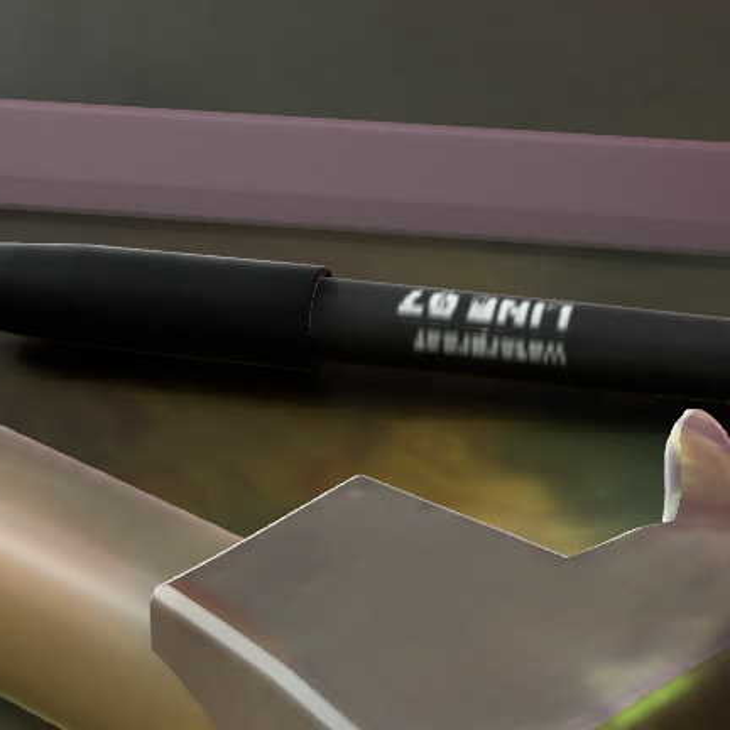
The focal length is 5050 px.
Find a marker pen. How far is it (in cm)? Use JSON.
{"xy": [580, 342], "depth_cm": 61.1}
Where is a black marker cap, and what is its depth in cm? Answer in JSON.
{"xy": [183, 305], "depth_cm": 62.5}
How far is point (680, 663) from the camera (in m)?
0.49
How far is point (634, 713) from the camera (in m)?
0.48
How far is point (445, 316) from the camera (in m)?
0.62
